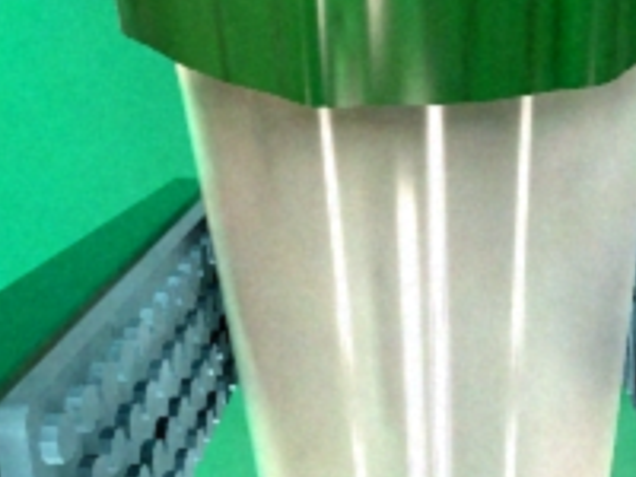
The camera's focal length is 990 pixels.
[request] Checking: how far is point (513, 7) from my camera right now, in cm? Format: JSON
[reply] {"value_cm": 6.3}
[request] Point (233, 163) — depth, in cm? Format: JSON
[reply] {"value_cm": 8.2}
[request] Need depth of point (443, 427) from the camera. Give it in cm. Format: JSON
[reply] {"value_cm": 8.9}
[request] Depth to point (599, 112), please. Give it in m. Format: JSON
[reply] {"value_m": 0.074}
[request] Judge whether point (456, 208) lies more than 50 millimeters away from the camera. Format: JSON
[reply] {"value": true}
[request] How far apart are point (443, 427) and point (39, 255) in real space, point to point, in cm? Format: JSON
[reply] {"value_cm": 8.9}
